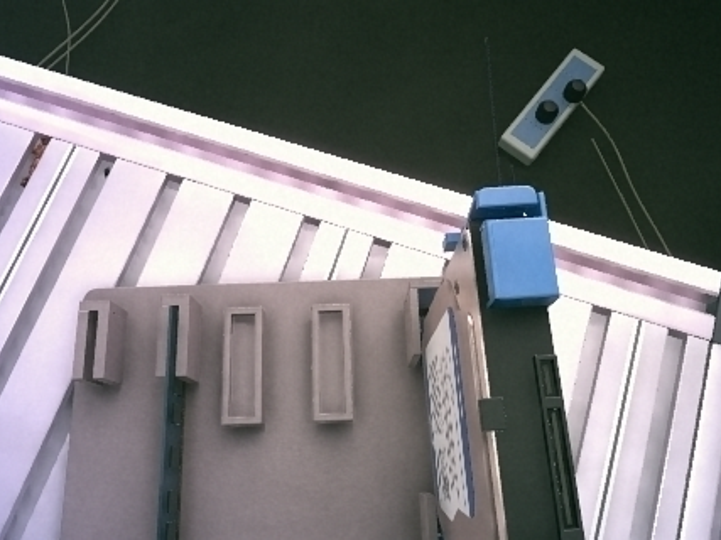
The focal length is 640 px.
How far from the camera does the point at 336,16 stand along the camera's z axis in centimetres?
133.4

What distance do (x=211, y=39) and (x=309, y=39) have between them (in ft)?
0.66

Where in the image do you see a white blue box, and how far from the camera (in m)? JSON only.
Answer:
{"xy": [537, 122], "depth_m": 1.221}

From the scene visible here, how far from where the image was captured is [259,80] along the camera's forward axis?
1293mm

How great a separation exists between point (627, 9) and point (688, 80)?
198 millimetres

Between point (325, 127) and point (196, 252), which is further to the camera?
point (325, 127)

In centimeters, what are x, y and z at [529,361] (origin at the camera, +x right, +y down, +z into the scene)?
(4.5, 2.5, 17.0)

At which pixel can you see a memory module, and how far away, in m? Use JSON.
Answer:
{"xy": [174, 458], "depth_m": 0.290}

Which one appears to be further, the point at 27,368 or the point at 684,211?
the point at 684,211

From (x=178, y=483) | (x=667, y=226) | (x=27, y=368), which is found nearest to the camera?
(x=178, y=483)

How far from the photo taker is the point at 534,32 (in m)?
1.32

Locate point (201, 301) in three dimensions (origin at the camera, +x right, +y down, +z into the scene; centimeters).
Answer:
(-8.1, 1.6, 32.9)

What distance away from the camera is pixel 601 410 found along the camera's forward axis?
12.50 inches

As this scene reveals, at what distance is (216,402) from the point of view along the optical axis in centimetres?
31.4

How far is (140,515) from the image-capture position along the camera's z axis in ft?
0.98

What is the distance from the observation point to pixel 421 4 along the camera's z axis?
134.1 centimetres

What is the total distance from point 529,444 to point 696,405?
19.9 centimetres

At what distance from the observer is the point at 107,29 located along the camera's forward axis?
52.33 inches

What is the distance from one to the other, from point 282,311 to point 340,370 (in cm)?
4.4
